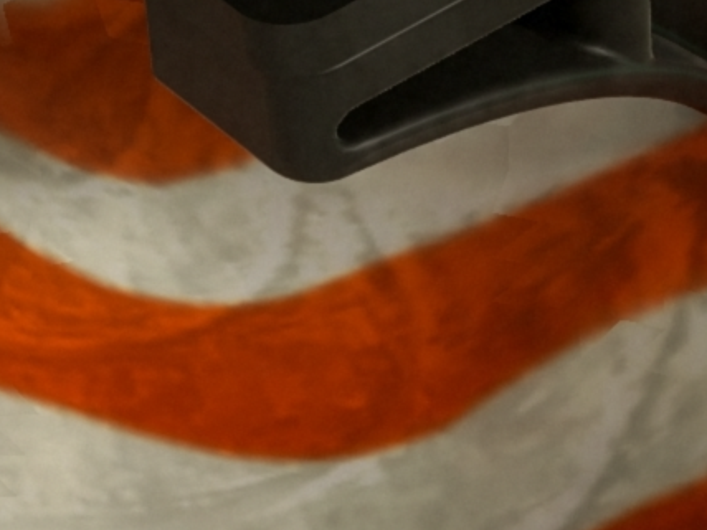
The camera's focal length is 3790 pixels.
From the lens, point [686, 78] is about 33.2cm away.
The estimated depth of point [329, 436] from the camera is 35.2cm.
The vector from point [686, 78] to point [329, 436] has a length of 4.9cm.
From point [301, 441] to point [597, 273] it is 3.2cm.
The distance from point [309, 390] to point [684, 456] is 3.9cm.
